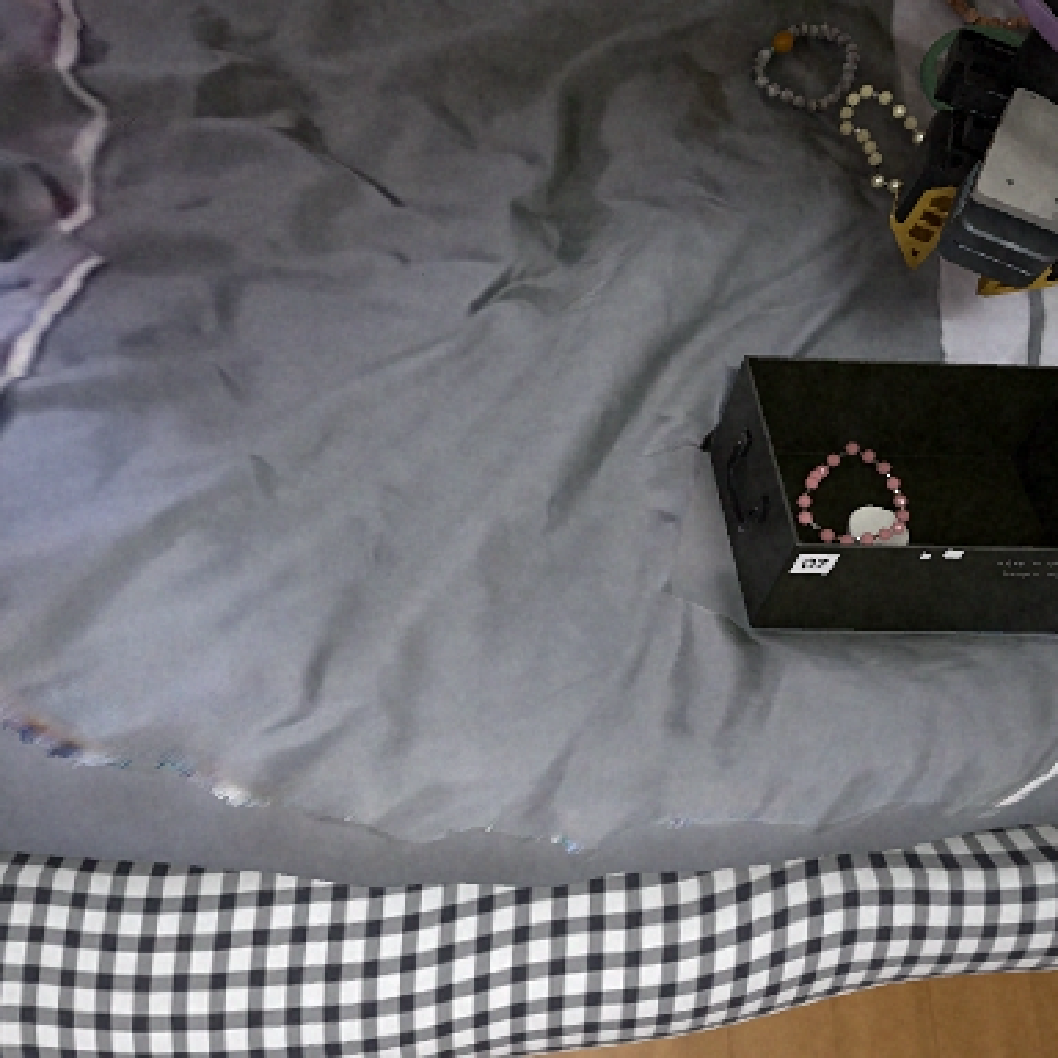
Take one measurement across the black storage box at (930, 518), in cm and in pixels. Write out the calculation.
Physical size ≈ 14.0 cm
Edge pixels: (929, 630), (933, 360)
Apparent size = √((933 - 929)² + (630 - 360)²) = 270 px
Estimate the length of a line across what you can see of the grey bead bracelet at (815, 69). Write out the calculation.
Physical size ≈ 5.7 cm
Edge pixels: (771, 43), (848, 89)
Apparent size = √((848 - 771)² + (89 - 43)²) = 90 px
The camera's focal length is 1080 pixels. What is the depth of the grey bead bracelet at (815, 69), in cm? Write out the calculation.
Depth = focal length × physical size / apparent size = 1080 × 5.7 / 90 = 68.4 cm
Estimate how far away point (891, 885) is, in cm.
50.7
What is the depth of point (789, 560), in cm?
48.7
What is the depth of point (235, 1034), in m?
0.484
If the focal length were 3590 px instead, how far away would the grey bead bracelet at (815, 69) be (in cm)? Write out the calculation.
Depth = focal length × physical size / apparent size = 3590 × 5.7 / 90 = 227.4 cm
